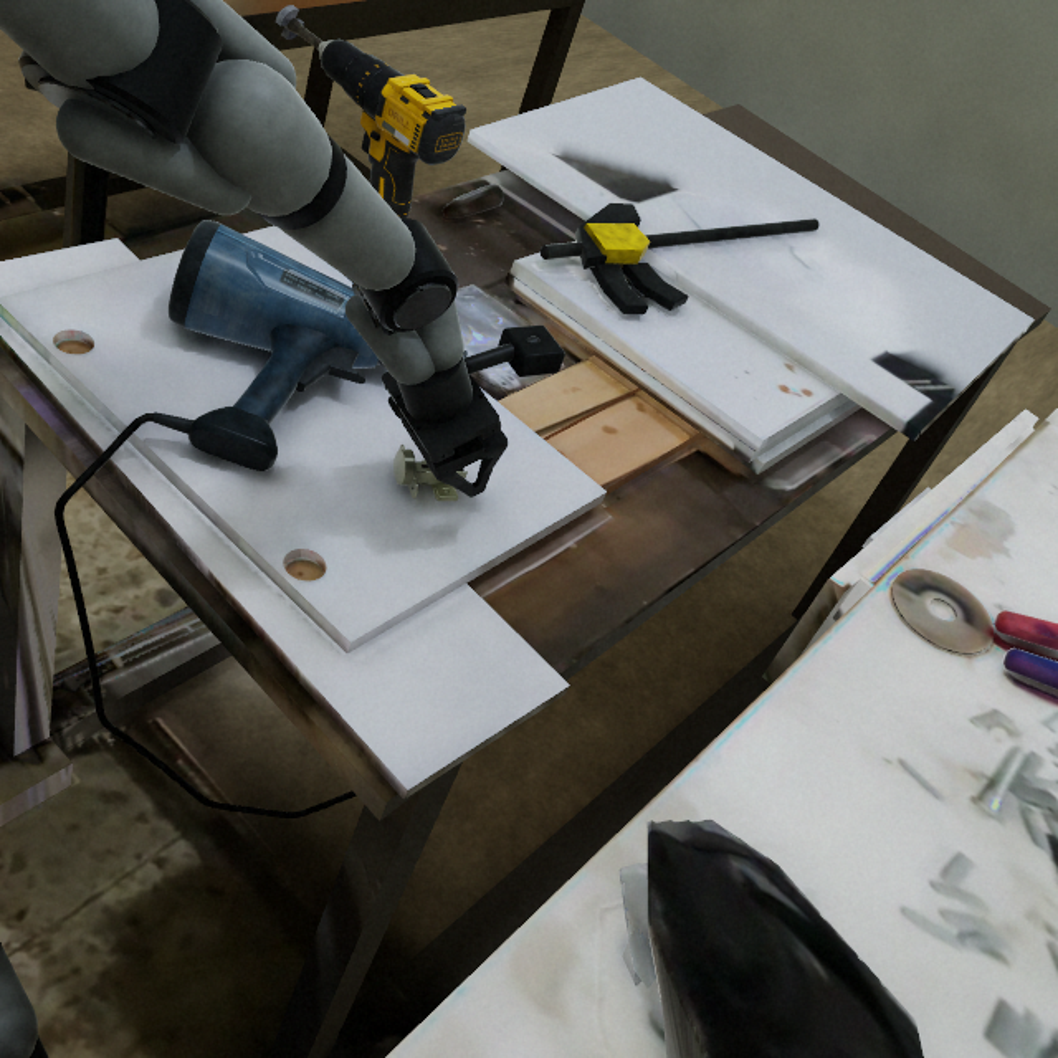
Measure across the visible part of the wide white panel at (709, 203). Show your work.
Physical size: about 65.6 cm
Opposite edges: (557, 102), (975, 381)
Apparent size = sqrt((975 - 557)^2 + (381 - 102)^2) = 503 px
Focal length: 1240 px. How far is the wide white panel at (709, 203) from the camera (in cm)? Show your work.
Depth = focal length * physical size / apparent size = 1240 * 65.6 / 503 = 161.7 cm
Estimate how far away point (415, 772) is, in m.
0.922
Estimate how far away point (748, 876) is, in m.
0.644
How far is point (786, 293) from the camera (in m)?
1.480
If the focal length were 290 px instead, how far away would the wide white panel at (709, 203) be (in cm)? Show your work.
Depth = focal length * physical size / apparent size = 290 * 65.6 / 503 = 37.8 cm
